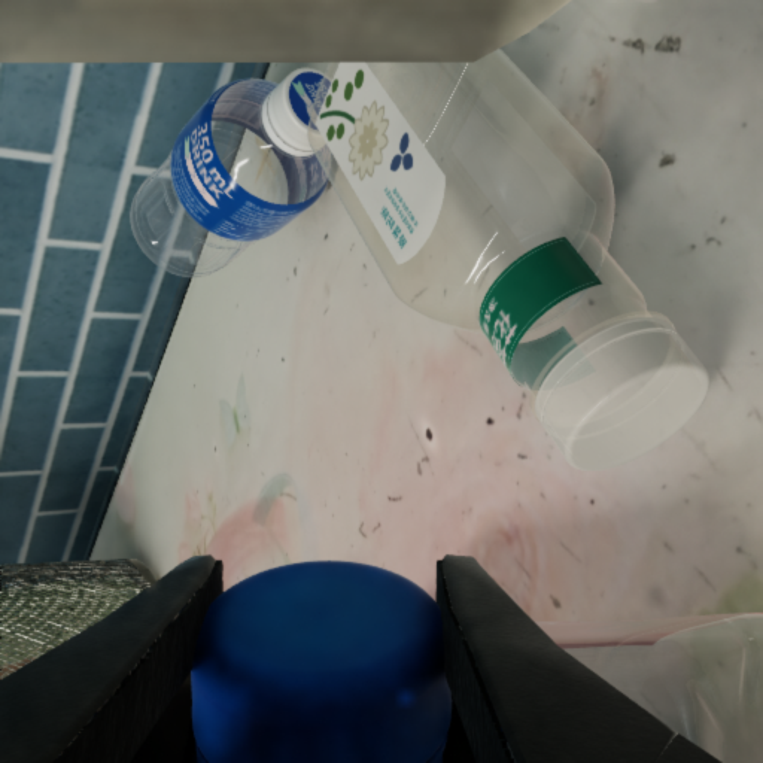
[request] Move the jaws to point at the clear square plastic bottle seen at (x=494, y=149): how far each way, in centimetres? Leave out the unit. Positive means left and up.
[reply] -3.6, +3.5
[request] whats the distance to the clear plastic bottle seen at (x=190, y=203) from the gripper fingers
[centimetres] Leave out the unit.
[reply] 30.7
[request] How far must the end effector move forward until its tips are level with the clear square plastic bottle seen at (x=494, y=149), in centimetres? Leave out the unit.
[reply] 13.6
